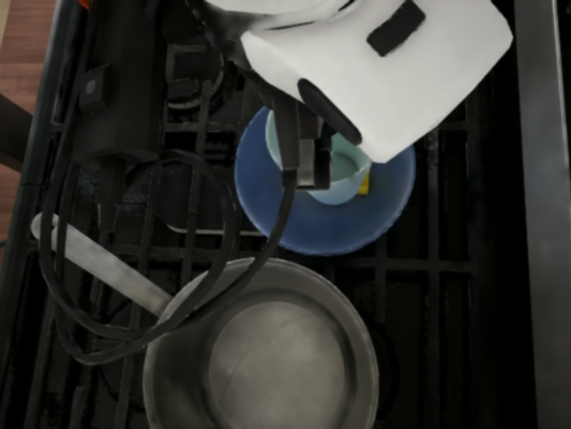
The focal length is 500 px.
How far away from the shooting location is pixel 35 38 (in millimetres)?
1836

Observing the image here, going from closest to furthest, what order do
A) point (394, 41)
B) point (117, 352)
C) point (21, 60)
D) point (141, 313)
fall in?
point (394, 41)
point (117, 352)
point (141, 313)
point (21, 60)

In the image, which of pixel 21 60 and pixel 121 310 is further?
pixel 21 60

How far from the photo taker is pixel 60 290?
0.215m

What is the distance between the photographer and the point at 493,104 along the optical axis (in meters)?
0.556

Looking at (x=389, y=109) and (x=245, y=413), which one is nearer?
(x=389, y=109)

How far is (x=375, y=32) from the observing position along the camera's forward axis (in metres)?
0.169

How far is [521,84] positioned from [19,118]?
78.0 cm

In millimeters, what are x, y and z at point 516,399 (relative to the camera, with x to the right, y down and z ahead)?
(209, 167, 462)

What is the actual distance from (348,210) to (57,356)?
379mm

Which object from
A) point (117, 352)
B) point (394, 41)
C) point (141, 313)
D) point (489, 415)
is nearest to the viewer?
point (394, 41)

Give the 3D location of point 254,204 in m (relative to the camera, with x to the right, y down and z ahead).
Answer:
(-0.031, -0.010, 0.502)

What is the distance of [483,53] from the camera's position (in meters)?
0.174

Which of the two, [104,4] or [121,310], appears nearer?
[104,4]

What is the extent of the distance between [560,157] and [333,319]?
0.791 ft

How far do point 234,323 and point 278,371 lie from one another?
0.212 feet

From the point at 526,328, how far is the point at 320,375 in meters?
0.189

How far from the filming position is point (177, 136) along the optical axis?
0.645 m

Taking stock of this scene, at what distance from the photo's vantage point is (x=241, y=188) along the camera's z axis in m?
0.485

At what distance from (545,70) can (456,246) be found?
0.200m

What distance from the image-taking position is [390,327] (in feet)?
1.791

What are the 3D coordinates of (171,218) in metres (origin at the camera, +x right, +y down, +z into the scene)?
(-0.135, 0.004, 0.586)

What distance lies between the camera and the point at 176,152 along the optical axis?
0.226m
